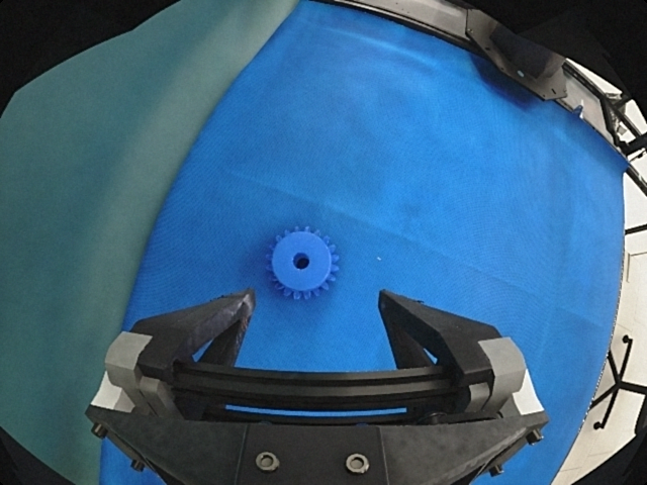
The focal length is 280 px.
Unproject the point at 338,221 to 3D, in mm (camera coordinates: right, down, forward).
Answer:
(15, -21, 282)

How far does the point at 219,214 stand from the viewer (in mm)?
281

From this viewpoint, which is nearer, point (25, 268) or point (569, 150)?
point (25, 268)

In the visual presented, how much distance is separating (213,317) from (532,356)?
36.5 cm

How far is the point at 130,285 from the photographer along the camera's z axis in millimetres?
262

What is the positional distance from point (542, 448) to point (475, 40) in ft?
2.010

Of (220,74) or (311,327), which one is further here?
(220,74)

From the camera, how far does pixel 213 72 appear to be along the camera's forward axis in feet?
0.918

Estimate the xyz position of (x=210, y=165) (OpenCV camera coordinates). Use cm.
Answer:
(-12.8, -8.8, 29.0)

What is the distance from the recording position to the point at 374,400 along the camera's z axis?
2.99 inches

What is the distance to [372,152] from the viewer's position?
0.969 feet

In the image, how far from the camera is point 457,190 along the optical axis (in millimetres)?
291

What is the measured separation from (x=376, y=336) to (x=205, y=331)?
203mm

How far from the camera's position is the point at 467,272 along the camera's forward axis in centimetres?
27.6

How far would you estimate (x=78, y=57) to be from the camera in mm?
118

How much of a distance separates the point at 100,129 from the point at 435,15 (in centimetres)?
52.6
